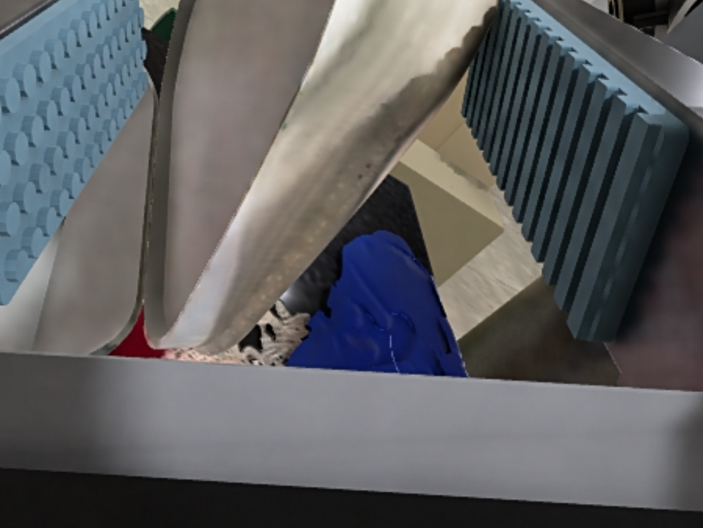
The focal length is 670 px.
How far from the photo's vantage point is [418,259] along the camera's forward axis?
40.4cm

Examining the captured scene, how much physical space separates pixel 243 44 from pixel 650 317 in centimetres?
13.4

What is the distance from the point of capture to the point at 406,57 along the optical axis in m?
0.094

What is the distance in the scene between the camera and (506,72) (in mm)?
90

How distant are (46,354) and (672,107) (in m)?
0.052

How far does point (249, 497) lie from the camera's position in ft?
0.065

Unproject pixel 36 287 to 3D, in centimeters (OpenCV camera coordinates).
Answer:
(-10.1, 0.7, 20.4)

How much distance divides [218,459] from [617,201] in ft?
0.153

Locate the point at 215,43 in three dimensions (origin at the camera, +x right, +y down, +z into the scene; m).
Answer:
(-0.043, -0.069, 0.200)

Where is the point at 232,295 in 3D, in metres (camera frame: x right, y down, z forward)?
(-0.025, 0.006, 0.134)

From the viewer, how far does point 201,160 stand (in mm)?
180

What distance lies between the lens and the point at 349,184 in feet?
0.368

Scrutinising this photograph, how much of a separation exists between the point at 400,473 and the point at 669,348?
0.041 meters

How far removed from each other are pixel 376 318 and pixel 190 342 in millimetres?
177

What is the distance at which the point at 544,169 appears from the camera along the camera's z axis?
2.97 inches

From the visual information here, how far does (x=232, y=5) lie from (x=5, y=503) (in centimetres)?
19.2

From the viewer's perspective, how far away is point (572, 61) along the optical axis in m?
0.069

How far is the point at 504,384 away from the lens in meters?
0.025
